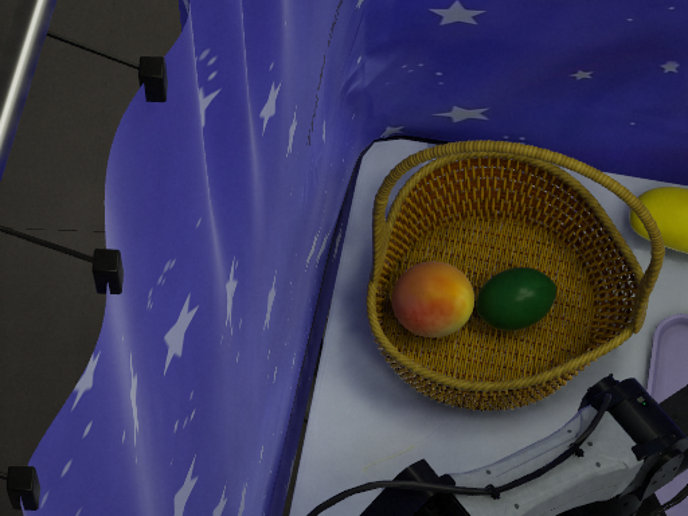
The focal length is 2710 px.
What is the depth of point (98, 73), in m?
3.524
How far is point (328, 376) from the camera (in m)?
2.519
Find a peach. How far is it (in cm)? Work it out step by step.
Location: (444, 297)
Opposite edges: (391, 299), (474, 299)
Size in the image = 474 - 391 = 83 px
Real size ~ 7.6 cm
Depth = focal length * real size / size in the image = 2710 * 7.6 / 83 = 248.1 cm
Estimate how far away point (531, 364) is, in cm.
251.0
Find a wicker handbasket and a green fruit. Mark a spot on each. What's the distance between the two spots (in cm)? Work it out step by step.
Wicker handbasket: pixel (484, 393), depth ~ 243.6 cm
Green fruit: pixel (526, 292), depth ~ 247.8 cm
Gap across the image ~ 9.9 cm
Depth gap = 247.8 - 243.6 = 4.2 cm
Total distance = sqrt(gap across the image**2 + depth gap**2) = sqrt(9.9**2 + 4.2**2) = 10.8 cm
